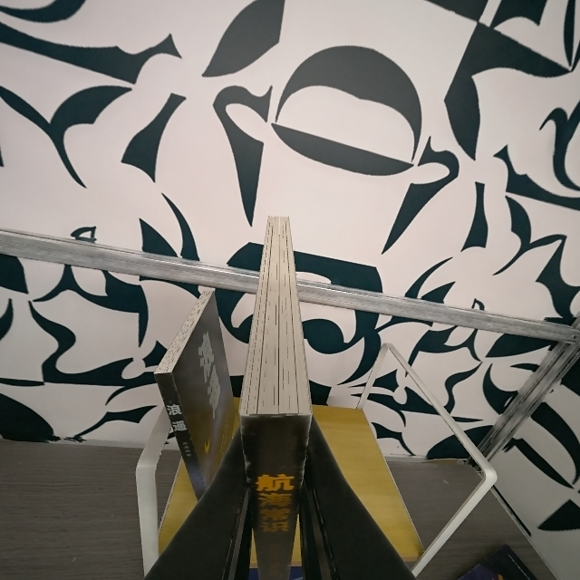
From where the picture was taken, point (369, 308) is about 42.4 cm away.
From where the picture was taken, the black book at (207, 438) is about 23.2 cm away.
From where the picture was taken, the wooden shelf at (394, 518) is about 29.6 cm away.
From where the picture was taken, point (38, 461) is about 43.6 cm away.
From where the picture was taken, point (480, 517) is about 52.2 cm away.
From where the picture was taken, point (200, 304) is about 26.4 cm away.
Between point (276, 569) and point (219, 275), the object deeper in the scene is point (219, 275).
